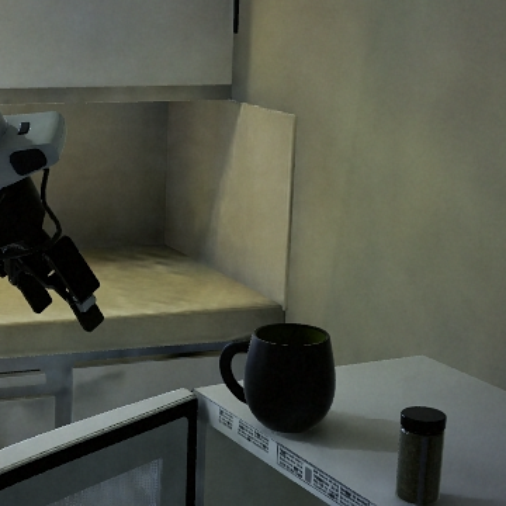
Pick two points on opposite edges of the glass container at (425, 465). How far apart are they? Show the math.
Actual span ≈ 4.2 cm
Edges: (397, 465), (441, 468)
Span in the image = √((441 - 397)² + (468 - 465)²) = 44 px
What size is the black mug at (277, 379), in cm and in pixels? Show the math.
Actual span ≈ 13.0 cm
Edges: (277, 323), (277, 431)
Span in the image = 431 - 323 = 108 px
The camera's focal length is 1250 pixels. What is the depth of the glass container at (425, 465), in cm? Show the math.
Depth = focal length × actual span / span in the image = 1250 × 4.2 / 44 = 119.3 cm
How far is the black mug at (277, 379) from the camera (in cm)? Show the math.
Depth = focal length × actual span / span in the image = 1250 × 13.0 / 108 = 150.5 cm
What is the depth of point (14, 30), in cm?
232.7
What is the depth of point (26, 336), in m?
2.204
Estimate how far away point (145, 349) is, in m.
2.332
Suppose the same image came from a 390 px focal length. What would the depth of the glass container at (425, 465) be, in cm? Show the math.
Depth = focal length × actual span / span in the image = 390 × 4.2 / 44 = 37.2 cm
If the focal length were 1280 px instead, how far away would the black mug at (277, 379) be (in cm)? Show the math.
Depth = focal length × actual span / span in the image = 1280 × 13.0 / 108 = 154.1 cm
